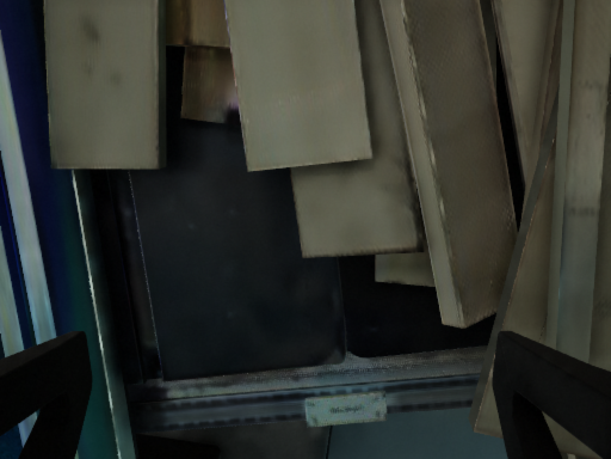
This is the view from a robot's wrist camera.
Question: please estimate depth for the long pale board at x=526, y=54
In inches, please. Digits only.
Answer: 14

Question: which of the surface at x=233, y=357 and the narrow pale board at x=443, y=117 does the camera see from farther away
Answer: surface at x=233, y=357

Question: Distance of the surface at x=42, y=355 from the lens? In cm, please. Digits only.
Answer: 13

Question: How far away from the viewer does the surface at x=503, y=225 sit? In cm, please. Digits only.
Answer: 37

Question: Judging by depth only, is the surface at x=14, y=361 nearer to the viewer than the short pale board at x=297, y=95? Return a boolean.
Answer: True

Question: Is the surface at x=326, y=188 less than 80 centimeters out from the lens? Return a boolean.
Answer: True

